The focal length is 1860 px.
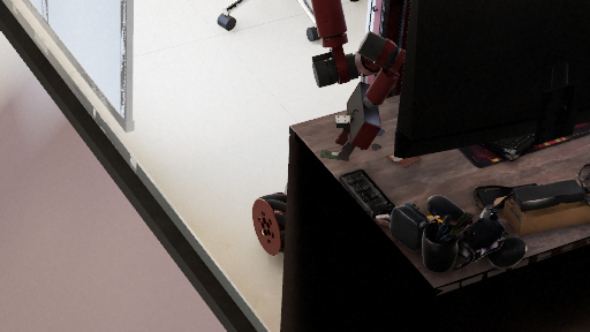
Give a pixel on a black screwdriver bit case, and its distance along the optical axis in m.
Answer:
(346, 180), 4.421 m

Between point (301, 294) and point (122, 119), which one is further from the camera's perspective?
point (122, 119)

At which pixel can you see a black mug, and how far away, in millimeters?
(445,253), 4153 millimeters

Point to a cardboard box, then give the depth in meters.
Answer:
(566, 218), 4.340 meters

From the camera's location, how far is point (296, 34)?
6330mm

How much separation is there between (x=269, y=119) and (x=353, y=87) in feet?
1.12

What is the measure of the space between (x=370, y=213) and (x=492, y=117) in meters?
0.39

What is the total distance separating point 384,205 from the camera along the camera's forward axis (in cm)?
435.5

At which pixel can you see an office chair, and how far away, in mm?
[221,22], 6300 mm

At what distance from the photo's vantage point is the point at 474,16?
3.99 meters

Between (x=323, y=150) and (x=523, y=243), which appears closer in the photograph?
(x=523, y=243)

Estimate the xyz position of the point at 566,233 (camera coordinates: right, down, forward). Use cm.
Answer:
(63.2, 15.7, 433.6)

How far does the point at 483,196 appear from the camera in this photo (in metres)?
4.42

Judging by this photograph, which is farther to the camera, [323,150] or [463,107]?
[323,150]

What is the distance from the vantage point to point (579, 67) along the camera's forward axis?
4180 mm

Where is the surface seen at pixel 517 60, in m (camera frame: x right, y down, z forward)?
(0.491, -0.232, 4.101)

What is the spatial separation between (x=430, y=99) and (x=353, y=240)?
1.774ft

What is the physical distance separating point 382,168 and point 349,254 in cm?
22.1

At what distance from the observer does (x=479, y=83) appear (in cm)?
409.6

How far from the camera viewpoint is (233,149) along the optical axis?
579.0 centimetres

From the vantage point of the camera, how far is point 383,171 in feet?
14.72
